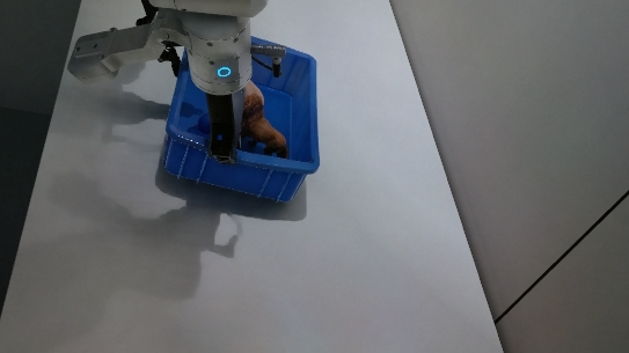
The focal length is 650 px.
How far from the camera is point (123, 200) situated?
726 mm

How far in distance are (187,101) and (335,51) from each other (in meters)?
0.318

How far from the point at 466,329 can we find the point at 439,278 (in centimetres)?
7.2

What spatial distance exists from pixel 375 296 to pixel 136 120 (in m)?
0.368

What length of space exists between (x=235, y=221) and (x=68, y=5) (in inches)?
39.78

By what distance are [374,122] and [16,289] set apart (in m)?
0.556

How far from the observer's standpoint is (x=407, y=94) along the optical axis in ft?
3.480

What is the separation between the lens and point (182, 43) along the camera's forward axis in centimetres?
54.7

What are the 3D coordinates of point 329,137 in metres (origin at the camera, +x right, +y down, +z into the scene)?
(0.021, -0.056, 0.921)

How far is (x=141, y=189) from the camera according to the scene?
2.446 feet

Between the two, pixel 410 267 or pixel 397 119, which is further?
pixel 397 119

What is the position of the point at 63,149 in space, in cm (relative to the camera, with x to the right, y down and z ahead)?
(-28.9, -3.1, 74.7)

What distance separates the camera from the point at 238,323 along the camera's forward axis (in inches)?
26.32

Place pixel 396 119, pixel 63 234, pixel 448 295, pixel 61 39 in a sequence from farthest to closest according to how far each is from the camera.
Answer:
pixel 61 39 > pixel 396 119 > pixel 448 295 > pixel 63 234

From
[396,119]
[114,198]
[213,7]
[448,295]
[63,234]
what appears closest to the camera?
[213,7]

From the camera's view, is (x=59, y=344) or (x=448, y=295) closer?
(x=59, y=344)

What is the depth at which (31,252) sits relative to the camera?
0.646 m

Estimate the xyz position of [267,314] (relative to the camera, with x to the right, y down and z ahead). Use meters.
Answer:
(-0.050, 0.146, 0.687)

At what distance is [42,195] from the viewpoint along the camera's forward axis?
696 mm

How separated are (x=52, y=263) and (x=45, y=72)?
1155mm

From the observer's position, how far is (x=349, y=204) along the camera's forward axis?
0.842m

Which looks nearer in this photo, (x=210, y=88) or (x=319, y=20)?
(x=210, y=88)

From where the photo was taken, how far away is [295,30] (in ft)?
3.540
